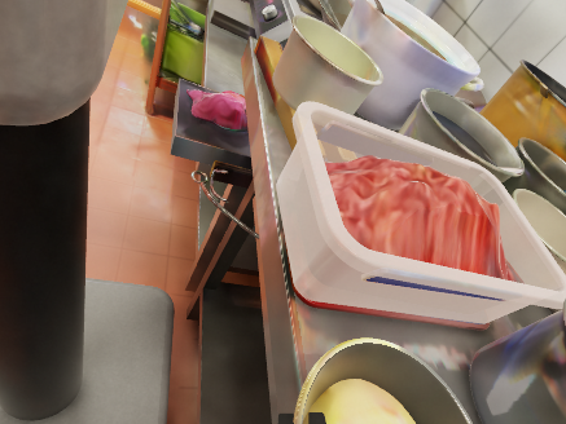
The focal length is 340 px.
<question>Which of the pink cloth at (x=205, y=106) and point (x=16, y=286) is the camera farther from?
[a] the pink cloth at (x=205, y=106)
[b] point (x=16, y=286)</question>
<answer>a</answer>
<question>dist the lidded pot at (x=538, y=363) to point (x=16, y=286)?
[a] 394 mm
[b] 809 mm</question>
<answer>a</answer>
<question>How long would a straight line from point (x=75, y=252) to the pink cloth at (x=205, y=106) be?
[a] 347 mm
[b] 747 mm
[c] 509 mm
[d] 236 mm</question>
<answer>c</answer>
